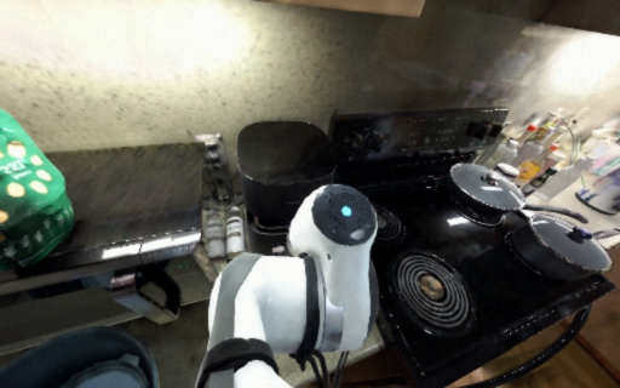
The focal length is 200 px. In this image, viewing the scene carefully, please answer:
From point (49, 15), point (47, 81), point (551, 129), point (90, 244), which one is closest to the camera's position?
point (90, 244)

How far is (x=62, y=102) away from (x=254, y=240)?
1.710ft

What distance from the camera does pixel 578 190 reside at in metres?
1.030

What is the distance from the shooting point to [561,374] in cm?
122.7

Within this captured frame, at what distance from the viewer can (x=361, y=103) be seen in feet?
2.263

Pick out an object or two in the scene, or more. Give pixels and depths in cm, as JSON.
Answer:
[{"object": "bottle", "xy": [528, 171], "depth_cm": 87.1}, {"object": "oven door handle", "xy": [540, 359], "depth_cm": 53.6}, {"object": "blue bowl", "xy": [30, 372], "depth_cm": 35.6}, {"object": "dark pot", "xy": [533, 251], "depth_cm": 62.2}]

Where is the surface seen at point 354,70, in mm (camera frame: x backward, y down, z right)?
(-602, -364, 131)

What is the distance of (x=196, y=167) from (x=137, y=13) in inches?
11.95

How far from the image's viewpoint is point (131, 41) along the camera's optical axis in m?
0.413

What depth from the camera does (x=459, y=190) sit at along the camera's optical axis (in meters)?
0.771

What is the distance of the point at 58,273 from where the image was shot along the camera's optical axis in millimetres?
298

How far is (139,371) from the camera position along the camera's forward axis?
0.396 metres

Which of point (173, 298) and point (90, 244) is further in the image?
point (173, 298)

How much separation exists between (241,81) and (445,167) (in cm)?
89.2

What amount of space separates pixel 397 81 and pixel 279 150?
476 mm

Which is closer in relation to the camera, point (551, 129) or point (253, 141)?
point (253, 141)

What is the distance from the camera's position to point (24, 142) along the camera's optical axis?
28.9cm

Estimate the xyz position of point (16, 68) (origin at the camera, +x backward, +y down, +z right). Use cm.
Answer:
(-39.0, -24.0, -56.2)
